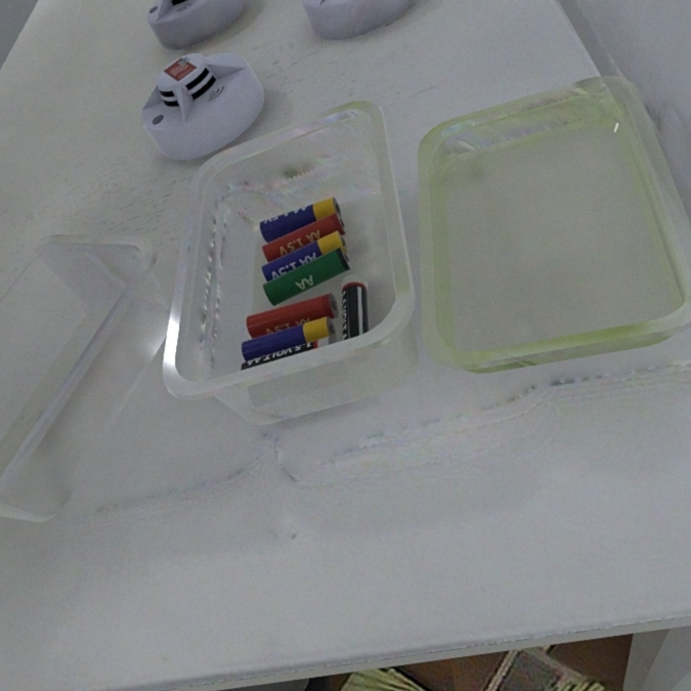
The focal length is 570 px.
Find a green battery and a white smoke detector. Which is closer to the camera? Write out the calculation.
Green battery: at (299, 274), depth ≈ 31.4 cm
White smoke detector: at (233, 96), depth ≈ 42.2 cm
Compare the depths: 31.4 < 42.2
Closer to the camera: green battery
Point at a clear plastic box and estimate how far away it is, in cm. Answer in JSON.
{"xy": [57, 401], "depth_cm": 27.2}
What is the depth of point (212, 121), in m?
0.421
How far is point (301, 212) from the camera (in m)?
0.342
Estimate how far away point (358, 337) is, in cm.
22.6
